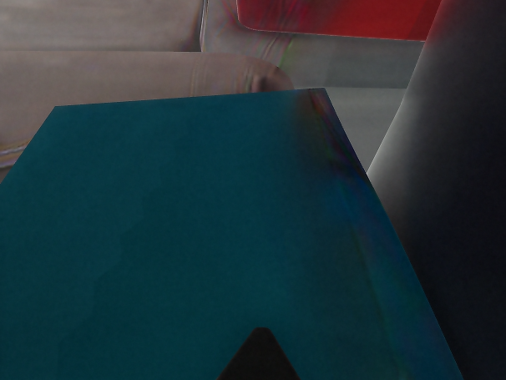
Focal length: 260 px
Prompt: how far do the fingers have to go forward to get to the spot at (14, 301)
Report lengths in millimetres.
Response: 8 millimetres

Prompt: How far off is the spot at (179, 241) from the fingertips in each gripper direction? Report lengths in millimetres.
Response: left by 31 millimetres, up by 22 millimetres, forward by 26 millimetres

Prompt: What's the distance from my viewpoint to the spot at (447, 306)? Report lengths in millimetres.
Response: 87 millimetres

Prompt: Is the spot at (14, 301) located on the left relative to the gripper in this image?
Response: yes

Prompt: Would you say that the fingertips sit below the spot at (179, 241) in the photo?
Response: yes

